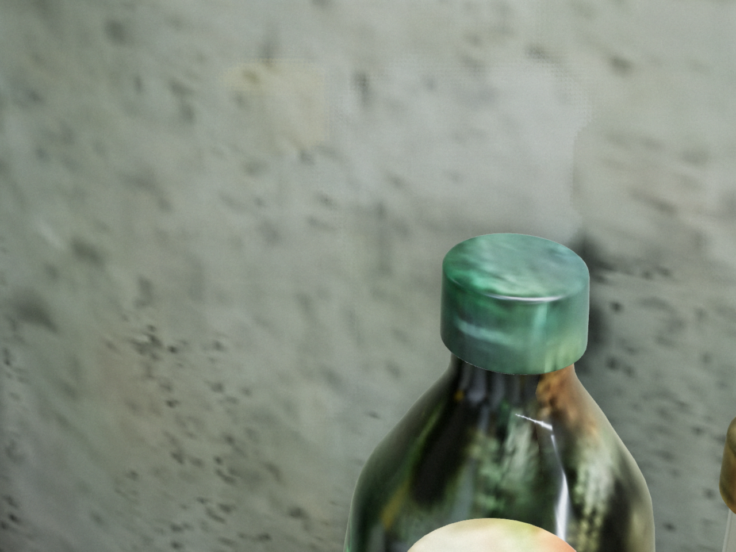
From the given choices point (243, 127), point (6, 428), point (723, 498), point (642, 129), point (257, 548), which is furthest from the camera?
point (6, 428)

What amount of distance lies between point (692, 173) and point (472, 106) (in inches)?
2.03

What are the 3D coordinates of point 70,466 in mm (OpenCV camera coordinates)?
(-88, 57, 481)

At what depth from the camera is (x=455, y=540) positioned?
0.219 meters

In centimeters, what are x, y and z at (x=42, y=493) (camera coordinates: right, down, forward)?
(-9.9, 6.6, 49.2)

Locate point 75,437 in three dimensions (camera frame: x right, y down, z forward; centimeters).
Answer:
(-8.6, 4.7, 47.4)

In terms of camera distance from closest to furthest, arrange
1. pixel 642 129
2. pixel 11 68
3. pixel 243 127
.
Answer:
1. pixel 642 129
2. pixel 243 127
3. pixel 11 68

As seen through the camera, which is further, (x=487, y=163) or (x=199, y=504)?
(x=199, y=504)

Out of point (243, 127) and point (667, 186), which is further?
point (243, 127)

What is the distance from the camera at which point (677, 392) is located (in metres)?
0.366

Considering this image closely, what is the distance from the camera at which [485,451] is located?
0.328 metres

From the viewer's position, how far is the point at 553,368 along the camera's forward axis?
32.2 centimetres

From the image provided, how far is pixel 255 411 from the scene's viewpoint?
433 mm

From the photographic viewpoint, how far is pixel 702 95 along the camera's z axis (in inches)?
13.08

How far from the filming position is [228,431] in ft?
1.449

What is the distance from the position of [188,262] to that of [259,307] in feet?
0.075

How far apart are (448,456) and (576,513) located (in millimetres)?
28

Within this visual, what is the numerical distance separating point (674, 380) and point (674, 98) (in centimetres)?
6.8

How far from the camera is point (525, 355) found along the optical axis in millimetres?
319

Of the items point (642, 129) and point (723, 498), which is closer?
point (723, 498)

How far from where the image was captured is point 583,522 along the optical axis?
12.96 inches

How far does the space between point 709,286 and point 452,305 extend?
6.3cm

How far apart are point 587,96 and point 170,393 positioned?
0.524 ft
